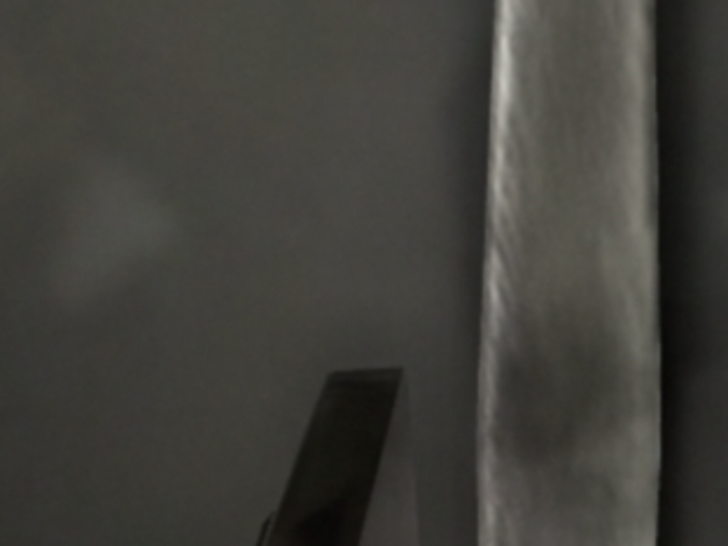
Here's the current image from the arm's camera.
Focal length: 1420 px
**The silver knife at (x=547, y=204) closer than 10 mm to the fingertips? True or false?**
false

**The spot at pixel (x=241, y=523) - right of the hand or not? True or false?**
false

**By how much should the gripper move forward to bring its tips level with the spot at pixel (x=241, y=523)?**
1.9 cm

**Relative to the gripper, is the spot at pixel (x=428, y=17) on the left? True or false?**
true

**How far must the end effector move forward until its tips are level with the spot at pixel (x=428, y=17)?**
1.0 cm

